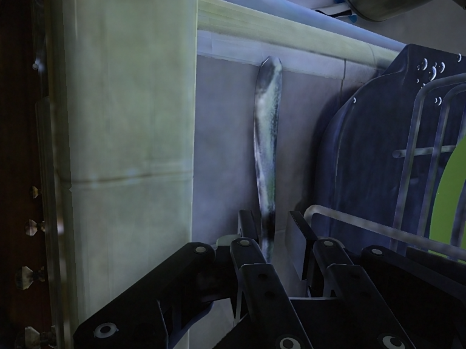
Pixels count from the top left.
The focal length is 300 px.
In which direction and by how much should the end effector translate sideways to align with the knob @ (25,274)?
A: left: 25.7cm
B: right: 25.7cm
A
How far is the point at (284,249) displaced sideways from the gripper fingers?
Right: 1.5cm
The point at (51,153) right of the gripper?
A: No
B: Yes
A
How far do the arm's fingertips sit from the silver fork @ (269,74)?
A: 17.5cm
B: 8.4cm
C: 36.2cm
B
How much do the fingers need to go left or right to get in line with the point at (307,53)?
A: right: 2.6cm
B: left: 2.6cm
A
Depth of the point at (307,53) from the viewer?
A: 64.9cm
B: 34.1cm
C: 17.9cm
C
